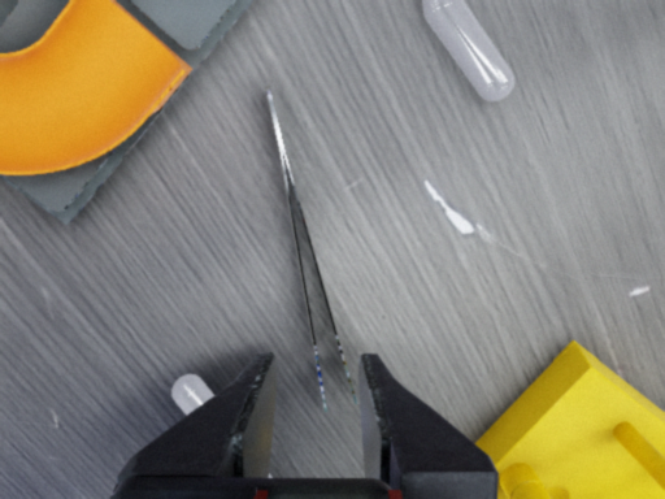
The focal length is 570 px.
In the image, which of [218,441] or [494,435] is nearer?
[218,441]

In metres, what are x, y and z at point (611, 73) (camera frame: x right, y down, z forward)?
(0.097, -0.061, 0.198)

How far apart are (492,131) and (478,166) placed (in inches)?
0.51

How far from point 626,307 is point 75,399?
219 millimetres

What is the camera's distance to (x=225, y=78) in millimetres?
182

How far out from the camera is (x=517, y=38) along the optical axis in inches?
7.48

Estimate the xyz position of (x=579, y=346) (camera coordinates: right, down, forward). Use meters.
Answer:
(0.101, 0.039, 0.232)

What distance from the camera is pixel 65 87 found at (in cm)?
16.1

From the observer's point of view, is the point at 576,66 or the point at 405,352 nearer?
the point at 576,66

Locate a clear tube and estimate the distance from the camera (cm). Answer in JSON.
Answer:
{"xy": [465, 30], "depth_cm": 17.4}

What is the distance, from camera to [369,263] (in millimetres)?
210

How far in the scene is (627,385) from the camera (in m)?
0.240

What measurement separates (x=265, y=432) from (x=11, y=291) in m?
0.102

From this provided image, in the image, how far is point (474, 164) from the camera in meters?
0.203

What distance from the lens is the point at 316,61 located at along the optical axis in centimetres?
18.4

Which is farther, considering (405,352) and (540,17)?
(405,352)

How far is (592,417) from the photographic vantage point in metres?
0.229

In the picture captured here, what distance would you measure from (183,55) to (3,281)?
100mm

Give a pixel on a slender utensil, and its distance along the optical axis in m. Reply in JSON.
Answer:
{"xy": [268, 92], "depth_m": 0.177}
